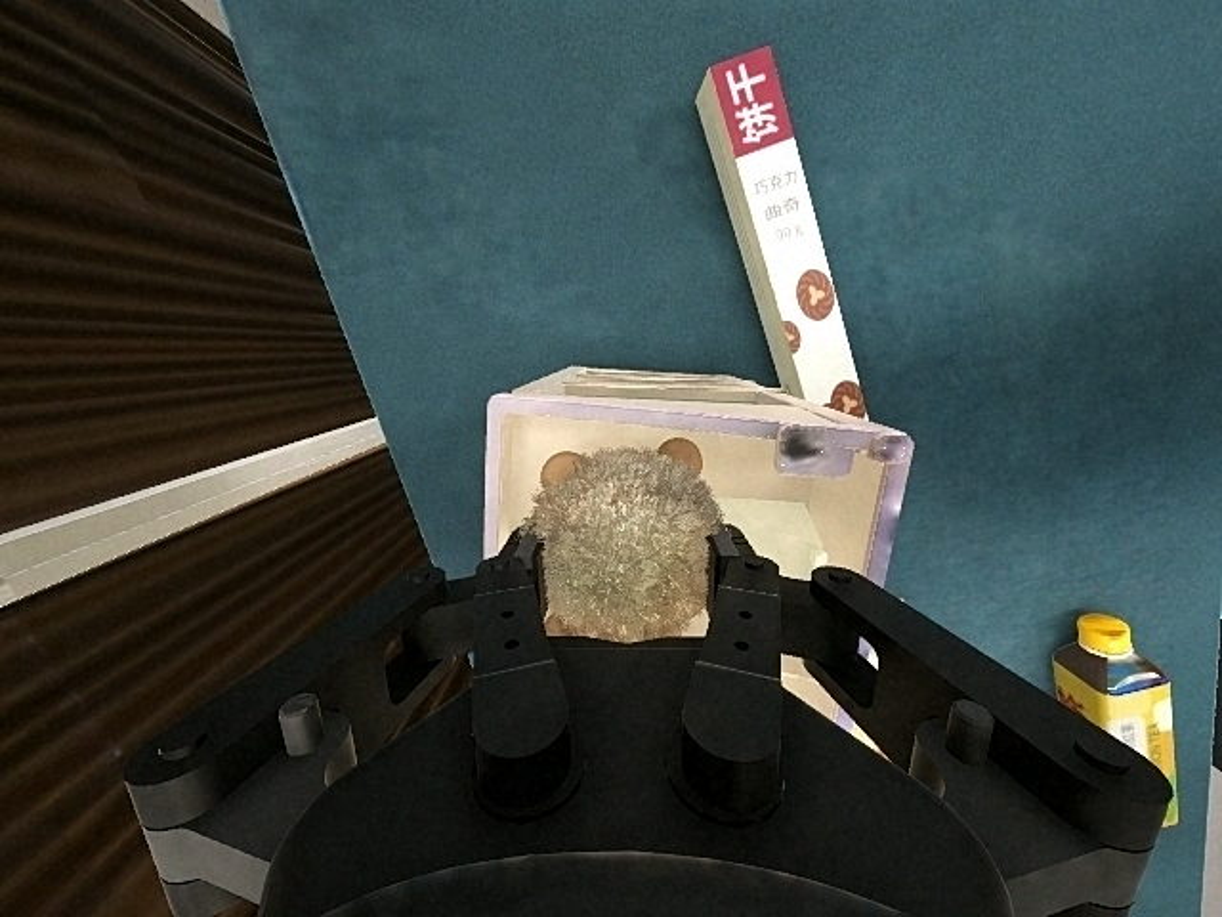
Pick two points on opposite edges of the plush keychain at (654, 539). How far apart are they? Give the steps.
Physical span ≈ 5.1 cm
Edges: (542, 553), (717, 532)
Span in pixels = √((717 − 542)² + (553 − 532)²) = 176 px
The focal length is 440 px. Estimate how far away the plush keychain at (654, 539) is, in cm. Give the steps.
Depth = focal length × physical span / span in pixels = 440 × 5.1 / 176 = 12.8 cm
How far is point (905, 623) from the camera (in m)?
0.09
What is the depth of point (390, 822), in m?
0.05
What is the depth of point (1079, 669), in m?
0.39
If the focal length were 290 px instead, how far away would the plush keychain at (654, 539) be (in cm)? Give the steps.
Depth = focal length × physical span / span in pixels = 290 × 5.1 / 176 = 8.4 cm
